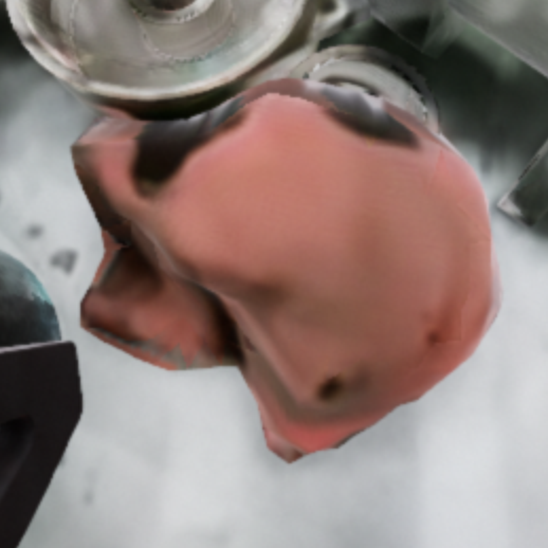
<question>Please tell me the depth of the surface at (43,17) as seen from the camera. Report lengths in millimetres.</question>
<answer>159 millimetres</answer>
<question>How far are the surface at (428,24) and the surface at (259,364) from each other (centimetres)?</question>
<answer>10.4 centimetres</answer>
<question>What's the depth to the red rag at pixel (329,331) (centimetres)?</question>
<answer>11.0 centimetres</answer>
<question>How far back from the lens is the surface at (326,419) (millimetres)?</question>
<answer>124 millimetres</answer>
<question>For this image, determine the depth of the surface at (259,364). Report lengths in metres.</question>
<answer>0.146 metres</answer>
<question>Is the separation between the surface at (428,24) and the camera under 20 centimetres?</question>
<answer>Yes</answer>
